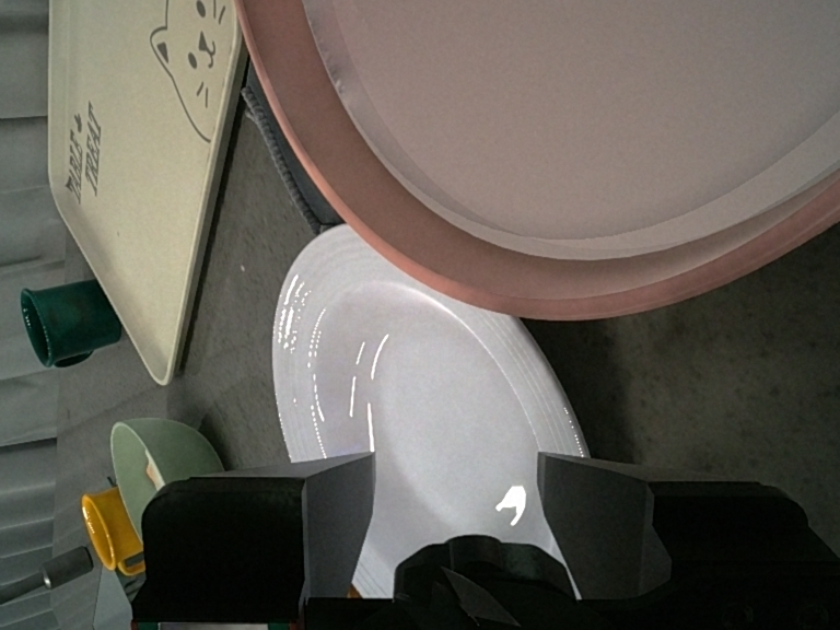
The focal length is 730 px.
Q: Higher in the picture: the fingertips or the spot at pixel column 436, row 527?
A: the fingertips
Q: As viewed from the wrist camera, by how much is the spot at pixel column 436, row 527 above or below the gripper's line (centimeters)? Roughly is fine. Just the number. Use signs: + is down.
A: 11
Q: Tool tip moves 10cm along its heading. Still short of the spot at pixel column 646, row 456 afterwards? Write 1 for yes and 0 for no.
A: 0
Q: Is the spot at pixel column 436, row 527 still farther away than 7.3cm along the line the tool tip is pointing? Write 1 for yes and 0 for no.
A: 1
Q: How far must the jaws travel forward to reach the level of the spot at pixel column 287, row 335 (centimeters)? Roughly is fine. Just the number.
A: 19
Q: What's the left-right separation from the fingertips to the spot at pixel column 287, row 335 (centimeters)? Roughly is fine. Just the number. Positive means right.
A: -8
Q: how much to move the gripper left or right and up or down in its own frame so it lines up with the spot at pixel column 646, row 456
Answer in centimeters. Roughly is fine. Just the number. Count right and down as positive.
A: (8, 3)
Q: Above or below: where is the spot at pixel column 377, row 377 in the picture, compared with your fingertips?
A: above
